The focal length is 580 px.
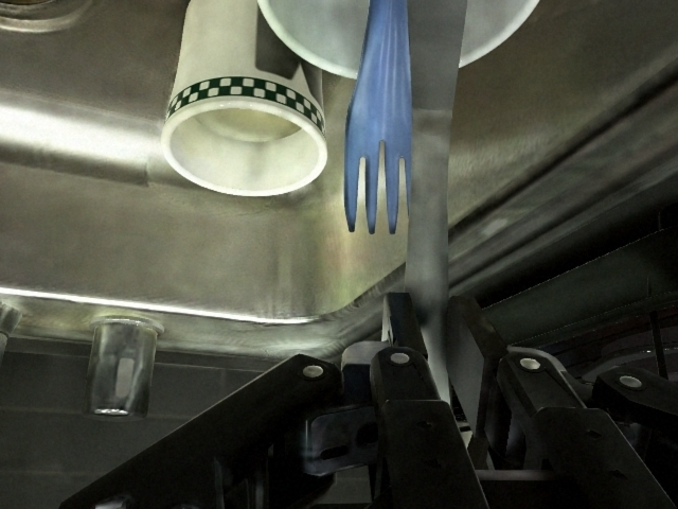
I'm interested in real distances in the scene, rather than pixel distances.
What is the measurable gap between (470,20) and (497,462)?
0.484 feet

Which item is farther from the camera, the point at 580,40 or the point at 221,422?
the point at 580,40

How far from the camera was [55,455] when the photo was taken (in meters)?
0.465

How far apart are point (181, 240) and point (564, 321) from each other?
0.258 meters

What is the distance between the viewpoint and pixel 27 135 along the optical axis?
1.266 ft

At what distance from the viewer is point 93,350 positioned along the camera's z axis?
0.388 meters

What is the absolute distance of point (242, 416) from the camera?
99 mm

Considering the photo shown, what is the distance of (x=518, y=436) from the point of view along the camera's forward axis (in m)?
0.122

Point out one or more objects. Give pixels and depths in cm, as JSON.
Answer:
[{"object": "black dish rack", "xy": [660, 353], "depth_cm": 21.6}]

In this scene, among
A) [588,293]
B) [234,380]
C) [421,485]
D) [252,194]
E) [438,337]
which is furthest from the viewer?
[234,380]

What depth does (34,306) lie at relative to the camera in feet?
1.225

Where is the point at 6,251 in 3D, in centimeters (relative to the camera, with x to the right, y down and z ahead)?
(-20.7, -0.2, 36.0)

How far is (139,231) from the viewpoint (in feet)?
1.305

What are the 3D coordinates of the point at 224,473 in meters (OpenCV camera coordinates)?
(-0.018, 0.034, 0.089)

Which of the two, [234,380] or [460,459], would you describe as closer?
[460,459]

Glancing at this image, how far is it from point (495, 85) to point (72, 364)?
0.413 meters

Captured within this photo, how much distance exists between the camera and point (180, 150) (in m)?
0.299
